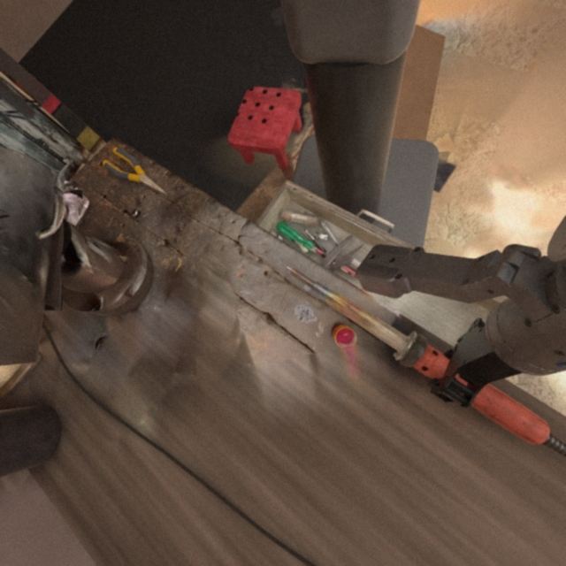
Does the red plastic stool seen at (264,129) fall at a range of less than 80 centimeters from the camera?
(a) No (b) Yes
(a) No

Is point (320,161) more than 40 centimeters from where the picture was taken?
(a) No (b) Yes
(b) Yes

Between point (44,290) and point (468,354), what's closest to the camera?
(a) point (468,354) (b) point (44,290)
(a) point (468,354)

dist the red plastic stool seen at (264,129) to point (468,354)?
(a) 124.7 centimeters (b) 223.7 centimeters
(a) 124.7 centimeters

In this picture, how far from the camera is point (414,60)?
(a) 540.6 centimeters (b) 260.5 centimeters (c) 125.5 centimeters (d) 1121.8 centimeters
(c) 125.5 centimeters

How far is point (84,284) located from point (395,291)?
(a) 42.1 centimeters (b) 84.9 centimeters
(a) 42.1 centimeters

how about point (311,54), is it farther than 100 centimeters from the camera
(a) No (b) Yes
(a) No

